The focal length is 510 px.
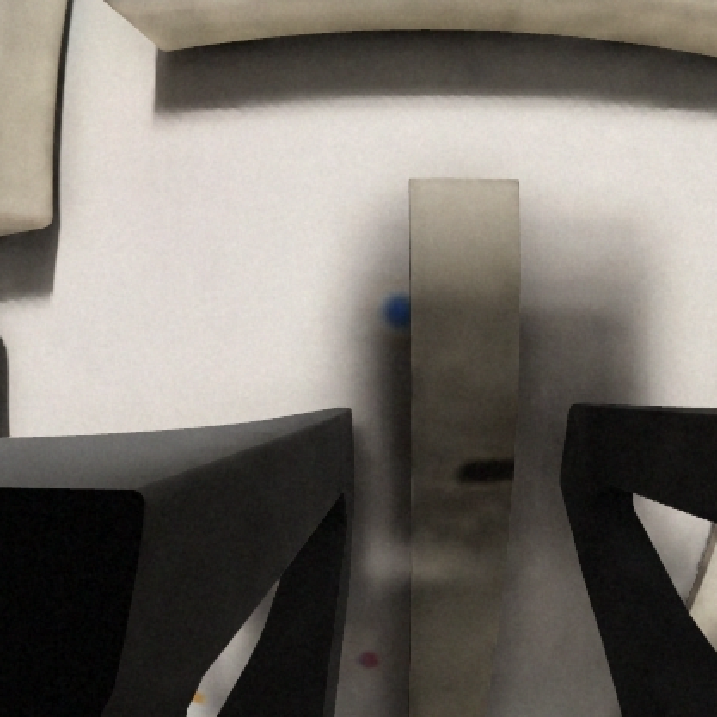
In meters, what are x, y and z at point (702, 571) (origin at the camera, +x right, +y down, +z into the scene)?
(0.069, 0.047, 0.083)

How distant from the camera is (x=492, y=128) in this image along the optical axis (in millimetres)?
74

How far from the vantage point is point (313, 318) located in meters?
0.083

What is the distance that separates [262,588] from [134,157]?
0.258 feet

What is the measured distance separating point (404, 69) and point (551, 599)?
102 millimetres

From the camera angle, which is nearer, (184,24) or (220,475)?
(220,475)

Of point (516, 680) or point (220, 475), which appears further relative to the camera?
point (516, 680)

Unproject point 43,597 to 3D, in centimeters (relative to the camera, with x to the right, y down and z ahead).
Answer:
(-1.9, 1.5, 2.5)

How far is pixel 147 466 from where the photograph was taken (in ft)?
0.066

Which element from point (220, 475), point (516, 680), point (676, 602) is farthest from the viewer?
point (516, 680)

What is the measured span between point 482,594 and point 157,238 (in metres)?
0.085

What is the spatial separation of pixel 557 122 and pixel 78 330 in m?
0.093

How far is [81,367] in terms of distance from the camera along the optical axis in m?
0.088

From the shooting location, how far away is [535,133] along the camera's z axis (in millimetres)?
73

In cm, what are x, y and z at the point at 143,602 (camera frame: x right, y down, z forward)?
(-0.7, 0.8, 1.5)

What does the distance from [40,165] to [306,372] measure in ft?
0.200

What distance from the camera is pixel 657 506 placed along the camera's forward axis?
0.084 metres

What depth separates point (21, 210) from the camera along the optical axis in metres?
0.071

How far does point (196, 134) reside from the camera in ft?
0.256

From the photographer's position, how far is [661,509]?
84 mm

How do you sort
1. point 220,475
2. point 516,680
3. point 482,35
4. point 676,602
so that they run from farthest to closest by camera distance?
point 516,680, point 482,35, point 676,602, point 220,475

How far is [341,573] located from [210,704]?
83mm
